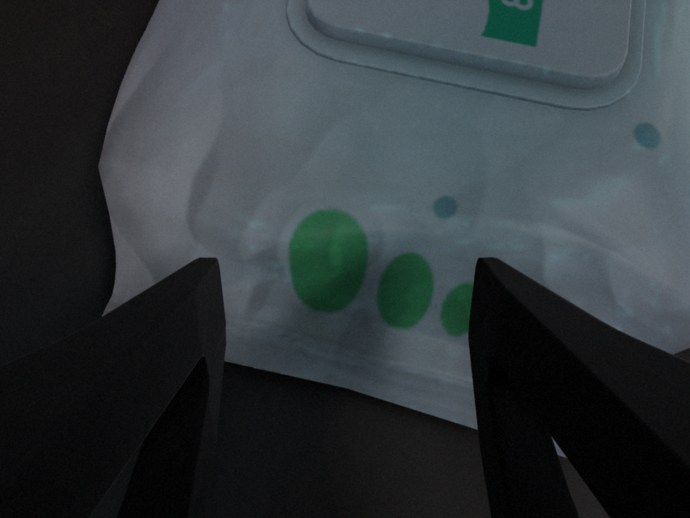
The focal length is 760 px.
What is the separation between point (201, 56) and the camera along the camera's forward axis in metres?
0.142

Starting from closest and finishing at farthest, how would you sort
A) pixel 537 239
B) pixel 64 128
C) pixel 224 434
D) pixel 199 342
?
1. pixel 199 342
2. pixel 537 239
3. pixel 224 434
4. pixel 64 128

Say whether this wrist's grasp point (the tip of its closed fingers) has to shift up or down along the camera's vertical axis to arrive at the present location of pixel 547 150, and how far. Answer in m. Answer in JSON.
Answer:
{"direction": "up", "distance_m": 0.024}

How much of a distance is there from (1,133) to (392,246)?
4.20 inches

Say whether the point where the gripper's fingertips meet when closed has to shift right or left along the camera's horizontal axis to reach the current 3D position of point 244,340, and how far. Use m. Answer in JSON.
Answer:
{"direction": "left", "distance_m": 0.019}

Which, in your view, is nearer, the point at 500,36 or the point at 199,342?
the point at 199,342

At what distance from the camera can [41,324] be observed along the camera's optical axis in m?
0.165

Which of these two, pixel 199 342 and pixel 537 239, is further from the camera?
pixel 537 239

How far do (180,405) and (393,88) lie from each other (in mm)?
72

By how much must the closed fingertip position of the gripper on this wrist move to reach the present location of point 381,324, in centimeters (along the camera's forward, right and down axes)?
(3.6, 0.7, 0.7)

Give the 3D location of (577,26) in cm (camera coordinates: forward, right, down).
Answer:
(13.9, 4.3, -4.3)

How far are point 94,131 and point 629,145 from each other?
0.401ft

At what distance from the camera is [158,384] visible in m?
0.074

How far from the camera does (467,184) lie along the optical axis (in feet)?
0.439

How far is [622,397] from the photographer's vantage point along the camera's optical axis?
5.6 centimetres

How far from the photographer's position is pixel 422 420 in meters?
0.161

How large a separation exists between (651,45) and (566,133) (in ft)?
0.093

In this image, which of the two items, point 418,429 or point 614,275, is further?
point 418,429

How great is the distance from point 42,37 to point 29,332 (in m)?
0.078

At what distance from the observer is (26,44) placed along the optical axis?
191 mm

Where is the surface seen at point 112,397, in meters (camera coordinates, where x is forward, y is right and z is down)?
(0.061, -0.019, 0.011)

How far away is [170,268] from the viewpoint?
14.4 cm

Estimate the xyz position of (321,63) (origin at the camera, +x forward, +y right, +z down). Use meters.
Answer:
(0.139, -0.004, -0.036)

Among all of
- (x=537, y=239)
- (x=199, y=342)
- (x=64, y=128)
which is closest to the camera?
(x=199, y=342)

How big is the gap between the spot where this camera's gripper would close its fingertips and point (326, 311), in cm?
3.6

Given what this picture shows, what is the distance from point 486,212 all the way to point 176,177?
5.5 cm

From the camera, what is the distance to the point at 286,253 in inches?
5.31
